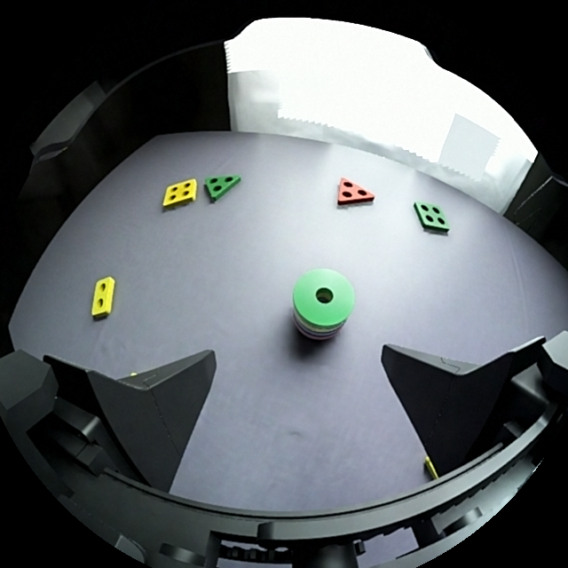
depth of the red triangle at (354, 193) relative to the green ring at (318, 311), how much more
I need it in m.
Answer: 0.094 metres
Which has the larger distance to the camera, the green triangle at (214, 185) or the green square at (435, 223)?
Answer: the green triangle
How far off is the yellow square at (174, 193) from point (166, 177), in m?
Answer: 0.082 metres
I'm wondering how far the yellow rectangle at (106, 296) is from the red triangle at (354, 193). I need it in m.
Answer: 0.316 metres
I'd like the distance from the camera to the yellow rectangle at (106, 296). I need it in m.
Answer: 0.183 metres
Find the distance between the yellow square at (174, 193) and the camera. I need it in m.
Answer: 0.255 metres
Guess how far point (166, 177) is from the lens. I need it in m.
Answer: 0.295 metres
Point (412, 469) — depth, in m?
Answer: 0.109 metres
